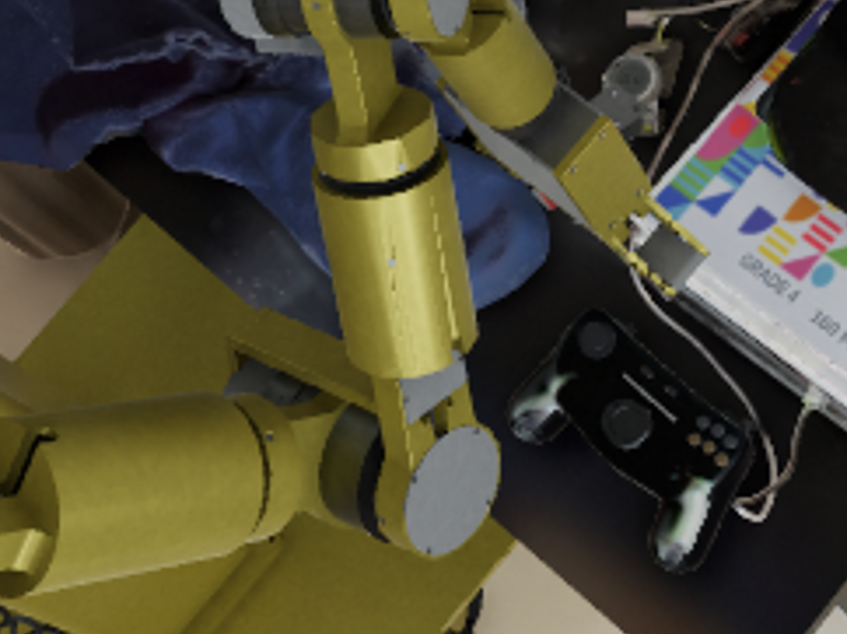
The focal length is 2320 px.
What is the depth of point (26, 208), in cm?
238.2
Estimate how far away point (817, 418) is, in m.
1.450
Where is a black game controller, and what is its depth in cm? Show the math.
Location: (603, 394)
Edges: (543, 360), (727, 510)
Span in pixels = √((727 - 543)² + (510 - 360)²) = 237 px
True span ≈ 15.1 cm
Depth = focal length · true span / span in pixels = 2320 · 15.1 / 237 = 147.8 cm
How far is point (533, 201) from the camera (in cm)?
155.7
